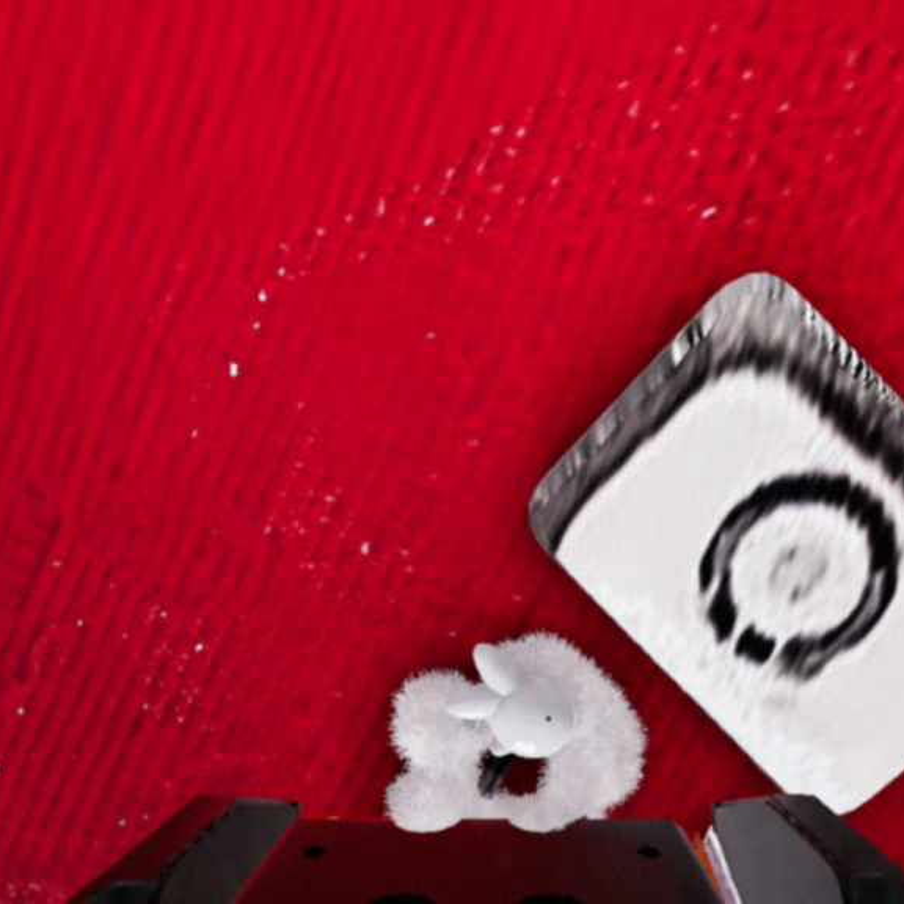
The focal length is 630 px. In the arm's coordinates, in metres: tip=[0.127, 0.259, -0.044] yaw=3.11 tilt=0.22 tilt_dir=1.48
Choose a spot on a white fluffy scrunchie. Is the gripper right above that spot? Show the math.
White fluffy scrunchie: at (579, 746)
Spot straight below the gripper: (502, 755)
Gap right in the picture: about 0.018 m
Gap up in the picture: about 0.001 m
Picture right, in the arm's axes = (cos(yaw), sin(yaw)) = (cos(3.11), sin(3.11)) = (-1.000, 0.032)
Picture up, in the arm's axes = (-sin(yaw), cos(yaw)) = (-0.032, -1.000)
Move = gap right * picture right + gap up * picture up = 0.018 * (-1.000, 0.032) + 0.001 * (-0.032, -1.000) = (-0.018, 0.000) m
Target = tip + move = (0.127, 0.259) + (-0.018, 0.000) = (0.109, 0.259) m
Length of the move = sqrt((-0.018)^2 + 0.000^2) = 0.018 m
Lined up (within 0.02 m)? 0.018 < 0.02, so yes
